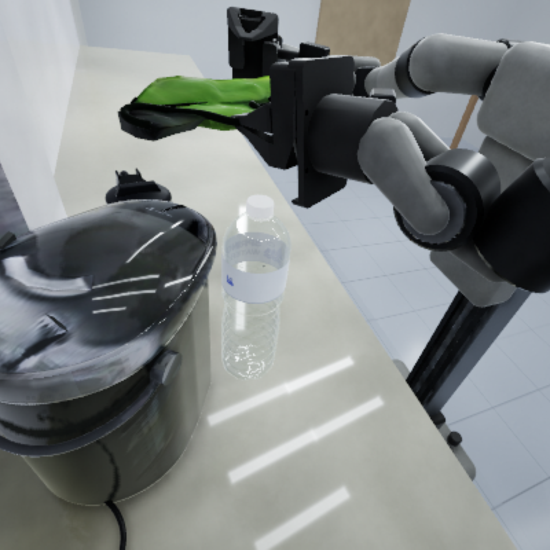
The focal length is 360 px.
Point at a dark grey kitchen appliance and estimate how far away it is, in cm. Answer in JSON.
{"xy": [73, 352], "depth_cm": 27.0}
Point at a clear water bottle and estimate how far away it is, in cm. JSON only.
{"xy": [248, 283], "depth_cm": 44.6}
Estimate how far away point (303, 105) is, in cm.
24.0
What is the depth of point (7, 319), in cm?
26.6
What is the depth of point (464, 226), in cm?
21.9
